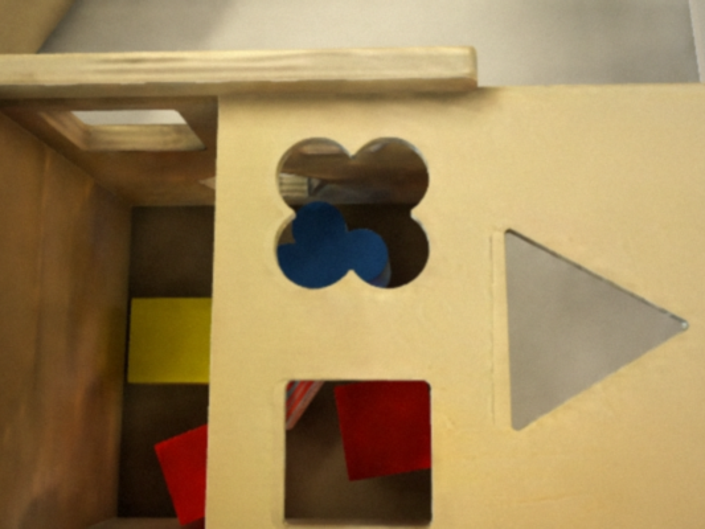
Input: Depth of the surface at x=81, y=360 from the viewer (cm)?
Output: roughly 28.6 cm
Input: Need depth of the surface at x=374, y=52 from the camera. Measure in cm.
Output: roughly 20.8 cm
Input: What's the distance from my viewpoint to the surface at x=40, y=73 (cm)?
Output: roughly 21.3 cm
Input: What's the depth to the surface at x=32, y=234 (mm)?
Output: roughly 250 mm
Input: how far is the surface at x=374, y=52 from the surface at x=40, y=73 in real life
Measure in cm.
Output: roughly 8.4 cm
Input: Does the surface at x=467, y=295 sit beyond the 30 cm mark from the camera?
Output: nope
